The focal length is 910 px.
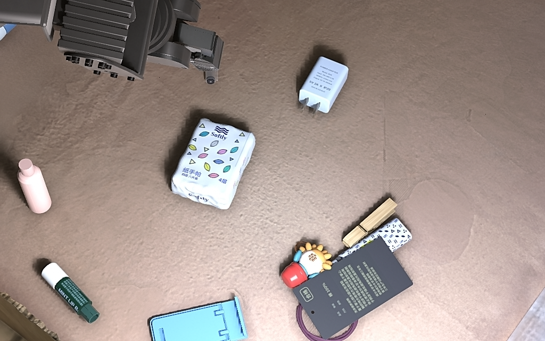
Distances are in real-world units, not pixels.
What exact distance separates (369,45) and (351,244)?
243mm

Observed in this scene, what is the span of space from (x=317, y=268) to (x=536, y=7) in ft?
1.346

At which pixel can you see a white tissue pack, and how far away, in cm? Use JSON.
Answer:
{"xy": [207, 165], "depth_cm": 84.9}

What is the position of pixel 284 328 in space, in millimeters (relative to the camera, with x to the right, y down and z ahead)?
(10, 138, 797)

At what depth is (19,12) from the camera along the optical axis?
0.532 m

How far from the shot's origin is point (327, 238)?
844mm

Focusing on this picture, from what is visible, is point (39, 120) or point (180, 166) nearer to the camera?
point (180, 166)

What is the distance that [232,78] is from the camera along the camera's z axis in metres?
0.936

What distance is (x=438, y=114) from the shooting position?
92.0cm

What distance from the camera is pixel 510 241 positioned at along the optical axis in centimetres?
84.8

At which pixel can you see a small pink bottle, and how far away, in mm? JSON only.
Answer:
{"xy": [41, 197], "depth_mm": 825}

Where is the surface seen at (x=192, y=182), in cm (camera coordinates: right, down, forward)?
(-7.3, 1.1, 83.7)

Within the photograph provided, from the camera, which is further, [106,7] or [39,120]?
[39,120]

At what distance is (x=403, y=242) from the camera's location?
83.3 centimetres

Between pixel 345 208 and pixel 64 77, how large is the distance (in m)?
0.317

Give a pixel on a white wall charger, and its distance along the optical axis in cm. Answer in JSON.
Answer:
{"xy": [312, 91], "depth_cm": 90.0}

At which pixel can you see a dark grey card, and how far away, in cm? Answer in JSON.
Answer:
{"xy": [356, 282], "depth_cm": 80.9}

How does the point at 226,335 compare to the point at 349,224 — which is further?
the point at 349,224

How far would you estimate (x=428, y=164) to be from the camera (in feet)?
2.916

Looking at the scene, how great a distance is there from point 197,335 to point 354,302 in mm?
140

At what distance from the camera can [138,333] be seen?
2.594 feet

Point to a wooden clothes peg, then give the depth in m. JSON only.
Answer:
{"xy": [362, 228], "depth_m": 0.836}
